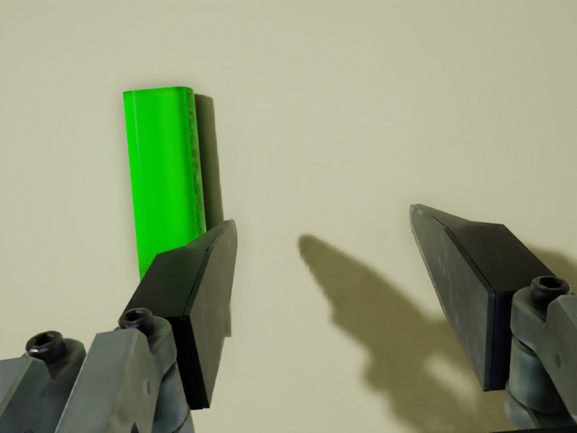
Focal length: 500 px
[request] Looking at the image, how far left or right of the fingertips is the green lighter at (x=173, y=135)?
Options: 4.7 centimeters left | 4.7 centimeters right
[reply] 4.7 centimeters left
[request] Is the point at (x=393, y=88) within 2 centimeters of the gripper's line of approach?
Options: No | Yes
[reply] No
[request] How far ahead of the fingertips is the green lighter, measured along the gripper's pointing direction?
Options: 2.7 centimeters | 1.2 centimeters
[reply] 2.7 centimeters
[request] Would moving the gripper 1.5 centimeters in its pointing direction leave it still before the point at (x=29, y=177)?
Options: No | Yes
[reply] Yes
